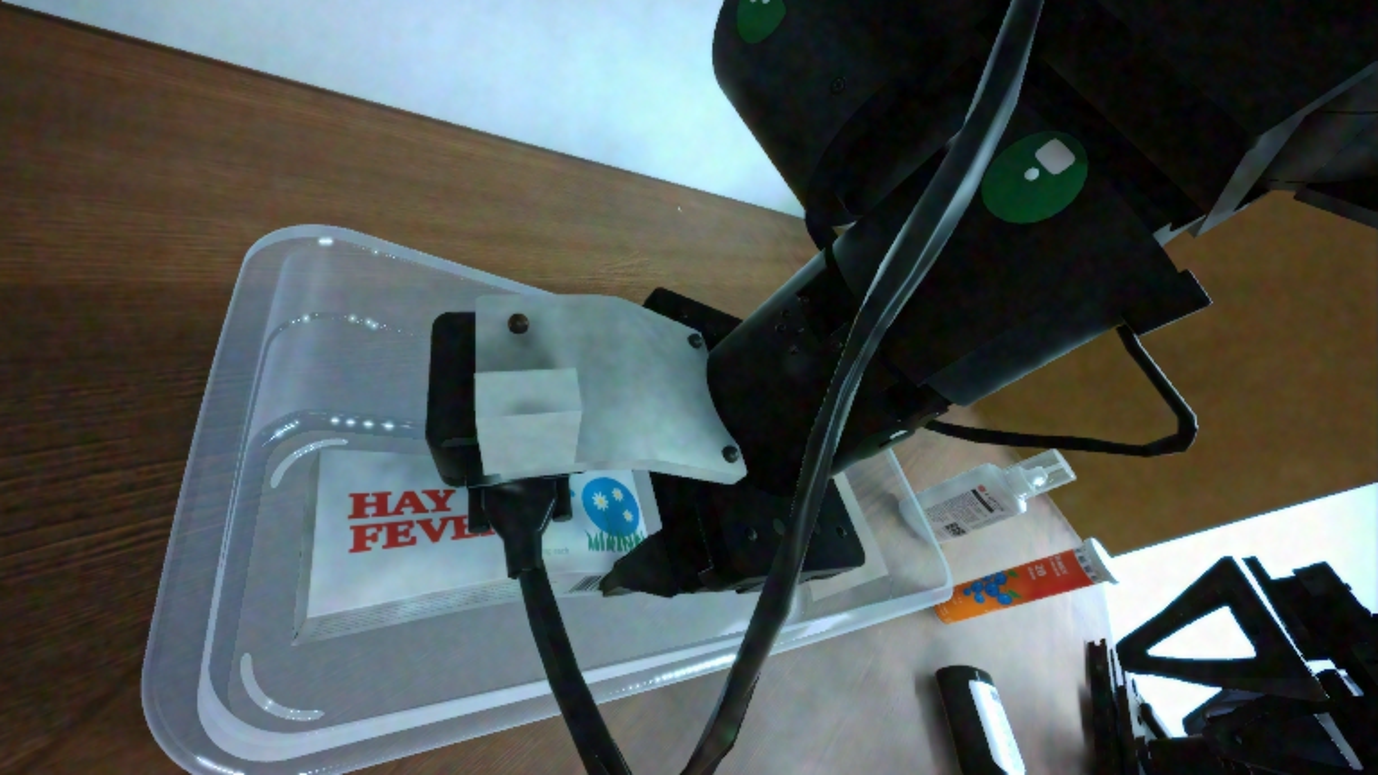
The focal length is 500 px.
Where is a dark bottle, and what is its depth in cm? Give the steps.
Pixel: (971, 693)
Edges: (949, 730), (1004, 715)
Size in pixels = sqrt((1004 - 949)**2 + (730 - 715)**2) = 57 px
Actual size ~ 4.2 cm
Depth = focal length * actual size / size in pixels = 500 * 4.2 / 57 = 36.8 cm
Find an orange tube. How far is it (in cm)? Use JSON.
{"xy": [1073, 571], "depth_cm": 38.3}
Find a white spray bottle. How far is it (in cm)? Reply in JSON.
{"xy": [944, 513], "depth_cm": 48.3}
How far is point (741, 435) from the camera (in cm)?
14.3
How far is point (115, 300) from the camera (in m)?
0.183
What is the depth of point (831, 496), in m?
0.175
